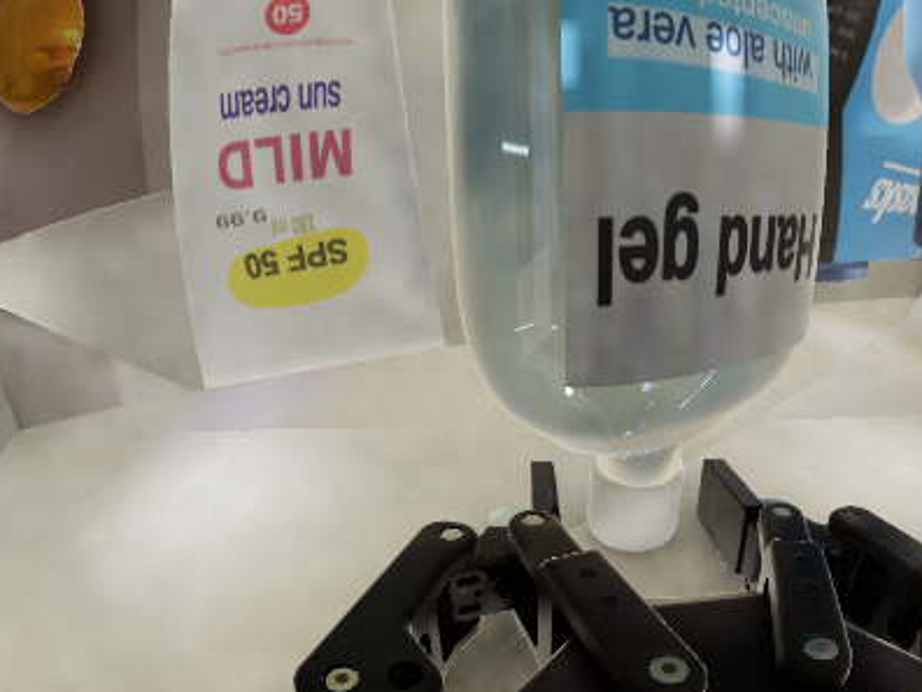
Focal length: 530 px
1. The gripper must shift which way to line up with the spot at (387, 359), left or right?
Left.
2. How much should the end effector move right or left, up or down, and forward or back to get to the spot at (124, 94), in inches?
Left by 7.8 in, then up by 6.1 in, then forward by 1.0 in.
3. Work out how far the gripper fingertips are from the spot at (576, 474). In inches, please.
1.2 in.
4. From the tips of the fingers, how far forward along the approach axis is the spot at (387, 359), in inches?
5.5 in.
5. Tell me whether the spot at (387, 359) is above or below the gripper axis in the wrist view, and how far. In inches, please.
Up by 0.6 in.
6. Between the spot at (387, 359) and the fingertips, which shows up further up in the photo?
The spot at (387, 359).
